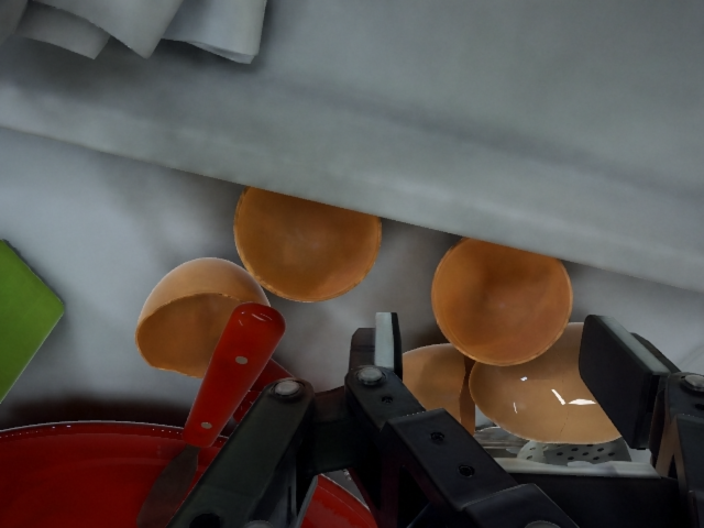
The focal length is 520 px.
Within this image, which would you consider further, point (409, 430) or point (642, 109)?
point (642, 109)

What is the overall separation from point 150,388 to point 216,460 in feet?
0.472

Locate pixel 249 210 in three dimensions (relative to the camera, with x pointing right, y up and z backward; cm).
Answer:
(-3.2, 1.7, -16.1)

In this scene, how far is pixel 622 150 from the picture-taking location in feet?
0.545

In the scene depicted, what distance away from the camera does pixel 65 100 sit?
0.127m

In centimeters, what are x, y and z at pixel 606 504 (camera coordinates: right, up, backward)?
(4.1, -3.9, -8.4)

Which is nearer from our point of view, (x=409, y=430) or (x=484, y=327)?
(x=409, y=430)

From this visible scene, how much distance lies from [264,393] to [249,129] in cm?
6.9

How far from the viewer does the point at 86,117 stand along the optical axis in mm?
128

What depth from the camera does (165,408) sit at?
0.744 ft

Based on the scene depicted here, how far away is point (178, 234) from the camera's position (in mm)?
182

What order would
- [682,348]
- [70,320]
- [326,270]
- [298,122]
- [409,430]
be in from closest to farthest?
[409,430]
[298,122]
[326,270]
[70,320]
[682,348]

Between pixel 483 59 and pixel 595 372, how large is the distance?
9.6 cm

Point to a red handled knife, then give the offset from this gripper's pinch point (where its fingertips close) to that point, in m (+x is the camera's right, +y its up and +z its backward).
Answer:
(221, 381), offset (-0.086, -0.016, -0.003)

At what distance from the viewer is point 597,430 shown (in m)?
0.178

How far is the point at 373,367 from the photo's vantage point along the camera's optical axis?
0.122 meters

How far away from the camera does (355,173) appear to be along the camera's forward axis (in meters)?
0.139

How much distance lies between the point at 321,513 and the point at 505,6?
0.745 feet
